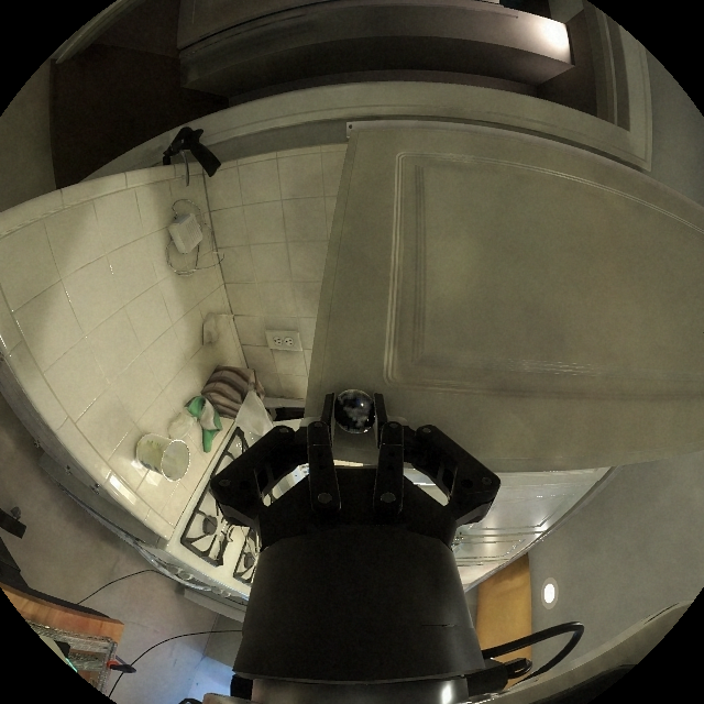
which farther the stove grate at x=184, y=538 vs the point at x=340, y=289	stove grate at x=184, y=538
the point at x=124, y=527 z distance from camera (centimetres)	54.2
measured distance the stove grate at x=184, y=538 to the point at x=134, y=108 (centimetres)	205.0
